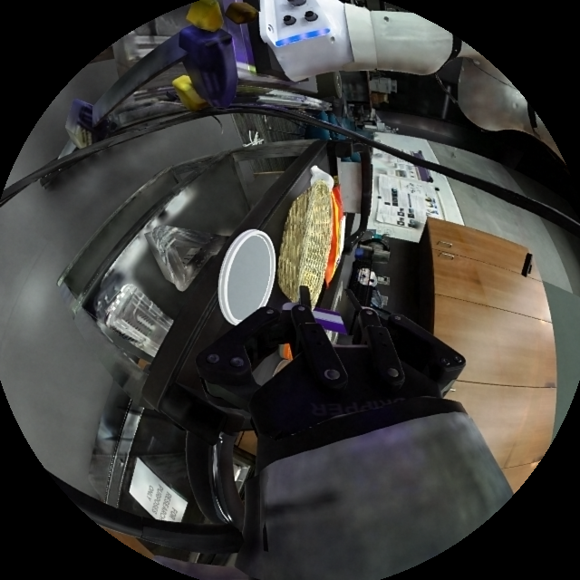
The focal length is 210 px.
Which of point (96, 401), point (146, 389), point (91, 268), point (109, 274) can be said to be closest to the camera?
point (146, 389)

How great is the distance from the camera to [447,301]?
3.021 ft

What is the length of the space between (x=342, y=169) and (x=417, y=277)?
111.4 centimetres

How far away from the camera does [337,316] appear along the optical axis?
0.46m

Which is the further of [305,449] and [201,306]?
[201,306]

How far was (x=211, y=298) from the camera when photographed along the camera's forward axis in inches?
7.88

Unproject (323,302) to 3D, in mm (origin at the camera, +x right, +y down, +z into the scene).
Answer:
(120, 43, 734)

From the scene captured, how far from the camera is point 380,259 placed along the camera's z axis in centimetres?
131.0

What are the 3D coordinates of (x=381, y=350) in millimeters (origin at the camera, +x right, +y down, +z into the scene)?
(40, 27, 84)

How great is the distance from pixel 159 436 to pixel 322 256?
2.631 feet

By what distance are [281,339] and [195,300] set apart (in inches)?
4.93

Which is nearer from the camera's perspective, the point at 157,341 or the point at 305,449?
the point at 305,449

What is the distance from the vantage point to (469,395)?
2.114ft

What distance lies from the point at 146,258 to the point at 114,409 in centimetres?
76.4

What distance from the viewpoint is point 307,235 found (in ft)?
0.89

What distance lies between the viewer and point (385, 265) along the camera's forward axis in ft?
4.83

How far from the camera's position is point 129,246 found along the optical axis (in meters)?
0.36
